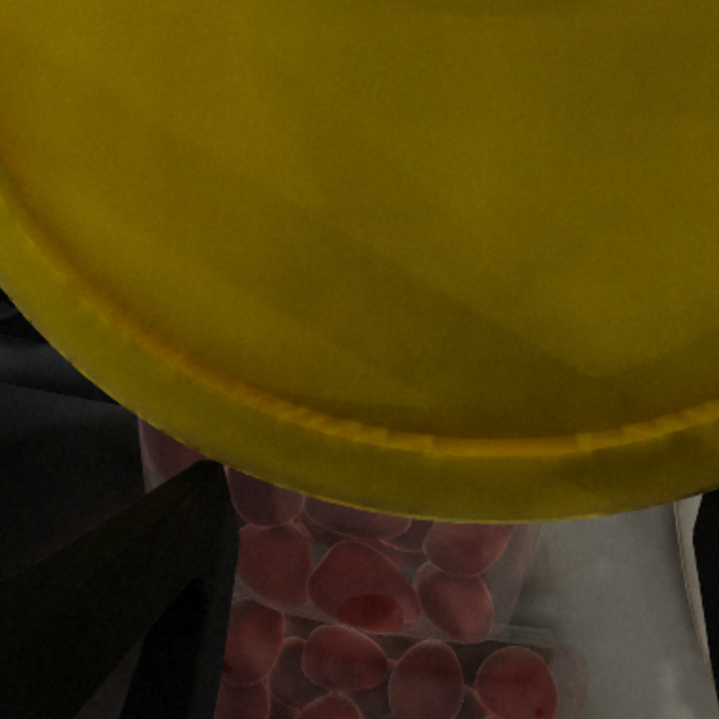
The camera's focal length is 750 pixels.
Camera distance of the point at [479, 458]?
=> 7.9 cm
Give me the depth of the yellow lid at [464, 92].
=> 7.3 cm
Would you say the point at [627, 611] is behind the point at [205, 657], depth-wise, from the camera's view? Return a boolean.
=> true
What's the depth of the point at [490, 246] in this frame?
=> 7.7 cm
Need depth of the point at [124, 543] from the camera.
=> 6.6 cm
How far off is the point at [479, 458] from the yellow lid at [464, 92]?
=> 3.9 cm
